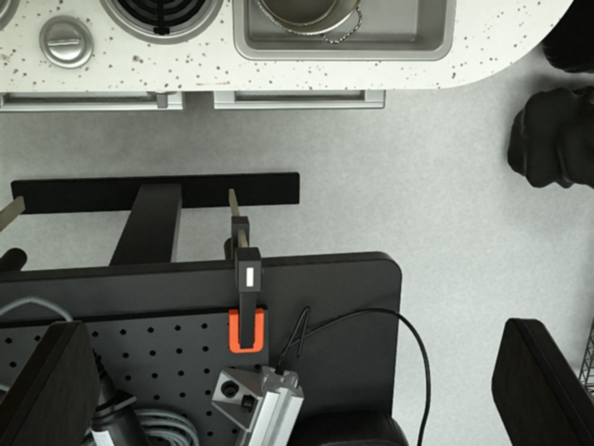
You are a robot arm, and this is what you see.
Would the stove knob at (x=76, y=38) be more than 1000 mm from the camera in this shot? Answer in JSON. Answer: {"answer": false}
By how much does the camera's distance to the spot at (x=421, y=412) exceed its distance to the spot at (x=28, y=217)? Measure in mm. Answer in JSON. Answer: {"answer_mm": 345}
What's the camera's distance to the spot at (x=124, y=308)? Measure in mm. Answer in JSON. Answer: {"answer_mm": 508}
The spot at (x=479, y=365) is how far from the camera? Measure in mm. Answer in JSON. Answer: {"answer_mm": 1486}
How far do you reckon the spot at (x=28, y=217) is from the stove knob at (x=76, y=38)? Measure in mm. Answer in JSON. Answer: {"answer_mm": 753}
